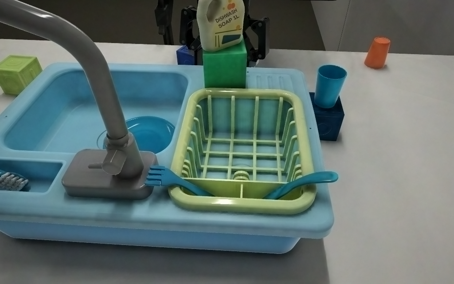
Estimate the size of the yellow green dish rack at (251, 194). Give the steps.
Actual size: about 14.1 cm
Opposite edges: (176, 146), (311, 153)
Size in pixels = sqrt((311 - 176)^2 + (153 - 146)^2) = 135 px
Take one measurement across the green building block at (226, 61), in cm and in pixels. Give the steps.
Actual size: about 5.4 cm
Opposite edges: (203, 61), (246, 61)
Size in pixels = 246 - 203 = 43 px
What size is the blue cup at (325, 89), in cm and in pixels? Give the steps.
Actual size: about 6.3 cm
Opposite edges: (320, 107), (334, 65)
Size in pixels = sqrt((334 - 320)^2 + (107 - 65)^2) = 44 px
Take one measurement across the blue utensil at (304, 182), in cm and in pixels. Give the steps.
Actual size: about 6.9 cm
Opposite edges: (266, 195), (336, 173)
Size in pixels = sqrt((336 - 266)^2 + (195 - 173)^2) = 73 px
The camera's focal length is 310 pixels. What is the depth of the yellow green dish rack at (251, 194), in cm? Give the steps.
Depth = focal length * actual size / size in pixels = 310 * 14.1 / 135 = 32.4 cm
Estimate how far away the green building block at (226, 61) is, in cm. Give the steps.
Depth = focal length * actual size / size in pixels = 310 * 5.4 / 43 = 38.9 cm
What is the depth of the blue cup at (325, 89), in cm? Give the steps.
Depth = focal length * actual size / size in pixels = 310 * 6.3 / 44 = 44.4 cm
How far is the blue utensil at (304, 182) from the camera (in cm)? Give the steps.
Depth = focal length * actual size / size in pixels = 310 * 6.9 / 73 = 29.3 cm
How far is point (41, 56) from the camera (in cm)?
69.2
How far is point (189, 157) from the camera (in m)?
0.369
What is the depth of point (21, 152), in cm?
34.0
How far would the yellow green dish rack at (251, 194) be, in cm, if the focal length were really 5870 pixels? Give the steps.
Depth = focal length * actual size / size in pixels = 5870 * 14.1 / 135 = 613.1 cm
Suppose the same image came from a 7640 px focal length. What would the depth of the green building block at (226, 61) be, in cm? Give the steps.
Depth = focal length * actual size / size in pixels = 7640 * 5.4 / 43 = 959.4 cm
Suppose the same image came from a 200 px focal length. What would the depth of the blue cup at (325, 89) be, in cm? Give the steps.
Depth = focal length * actual size / size in pixels = 200 * 6.3 / 44 = 28.6 cm
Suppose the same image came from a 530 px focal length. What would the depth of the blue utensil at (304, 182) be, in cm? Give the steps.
Depth = focal length * actual size / size in pixels = 530 * 6.9 / 73 = 50.1 cm
